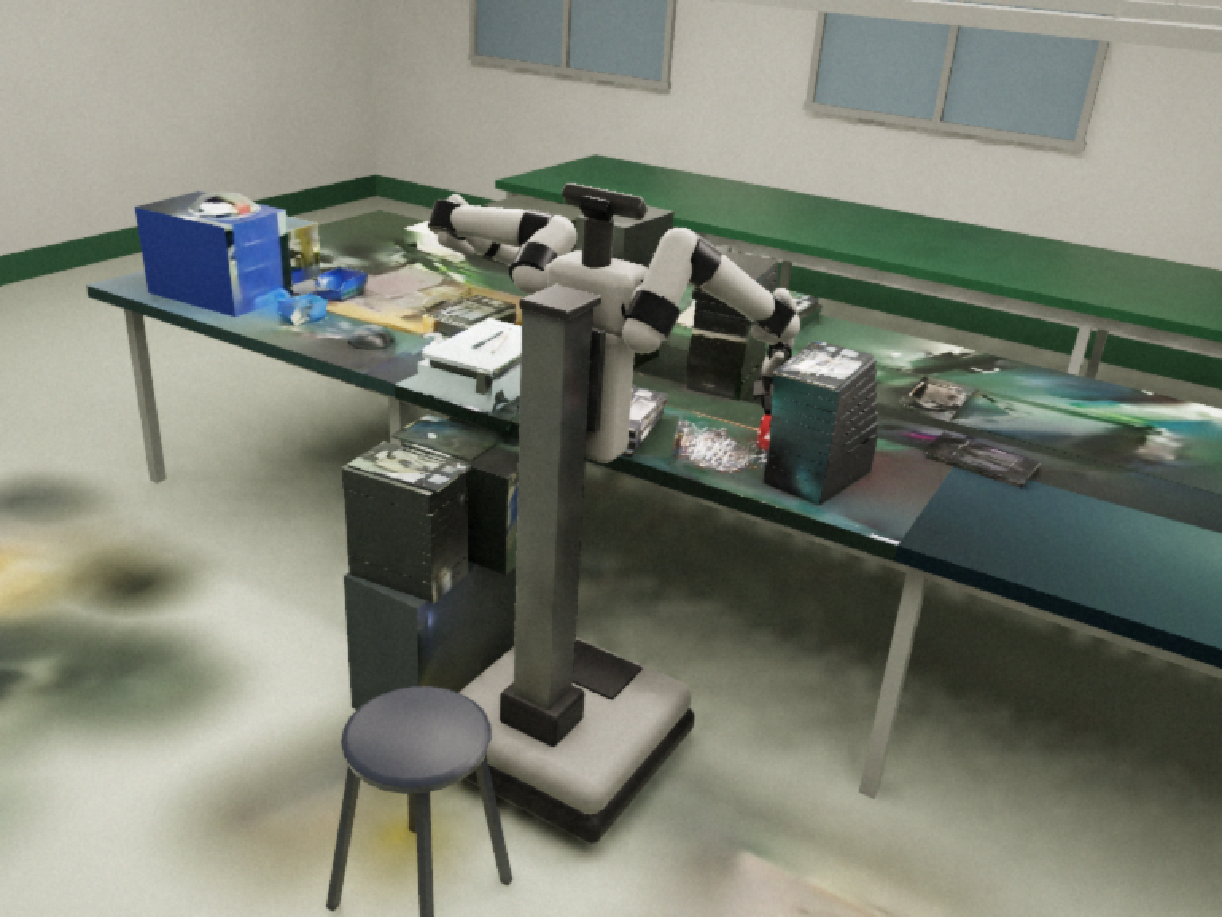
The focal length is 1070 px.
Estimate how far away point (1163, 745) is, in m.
2.865
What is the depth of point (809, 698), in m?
2.953
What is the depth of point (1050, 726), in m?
2.907
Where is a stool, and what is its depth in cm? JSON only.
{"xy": [417, 729], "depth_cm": 208.7}
